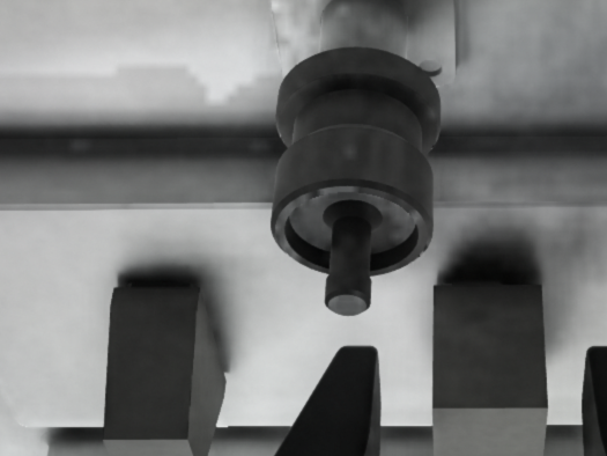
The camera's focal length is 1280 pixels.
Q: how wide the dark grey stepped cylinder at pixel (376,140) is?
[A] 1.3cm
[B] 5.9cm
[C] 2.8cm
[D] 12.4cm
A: A
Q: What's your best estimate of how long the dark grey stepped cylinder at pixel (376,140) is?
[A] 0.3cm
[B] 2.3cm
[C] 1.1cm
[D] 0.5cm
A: B
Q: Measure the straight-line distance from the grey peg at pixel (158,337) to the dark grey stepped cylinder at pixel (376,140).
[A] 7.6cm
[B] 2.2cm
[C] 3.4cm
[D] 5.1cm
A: D
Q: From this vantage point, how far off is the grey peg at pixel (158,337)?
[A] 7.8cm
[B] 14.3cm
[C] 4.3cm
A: B
